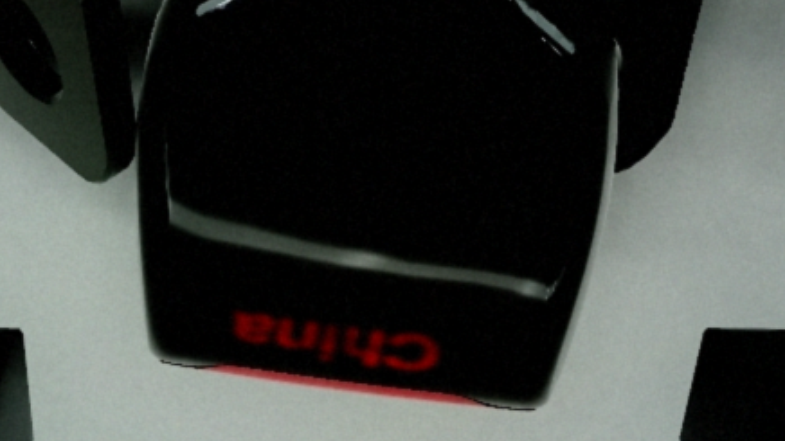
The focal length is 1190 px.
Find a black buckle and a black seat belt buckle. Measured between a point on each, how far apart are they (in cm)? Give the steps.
Black buckle: pixel (393, 137), depth ≈ 11.3 cm
Black seat belt buckle: pixel (90, 36), depth ≈ 11.1 cm
Offset in the image plane ≈ 3.0 cm
Depth offset = 11.3 - 11.1 = 0.2 cm
Straight-line distance = √(offset in the image plane² + depth offset²) = √(3.0² + 0.2²) = 3.0 cm
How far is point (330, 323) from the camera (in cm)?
12.3
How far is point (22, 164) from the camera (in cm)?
15.3
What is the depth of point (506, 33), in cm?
11.5
